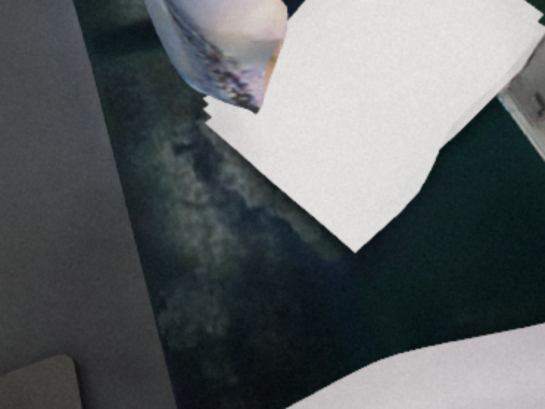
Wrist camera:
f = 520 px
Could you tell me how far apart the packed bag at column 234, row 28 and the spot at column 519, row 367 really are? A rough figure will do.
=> Roughly 7 in
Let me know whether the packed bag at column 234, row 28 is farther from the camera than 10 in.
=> No
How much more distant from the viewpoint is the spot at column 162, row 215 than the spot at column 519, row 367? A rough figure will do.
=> Roughly 6 in
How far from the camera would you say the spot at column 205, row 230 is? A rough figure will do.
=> Roughly 14 in
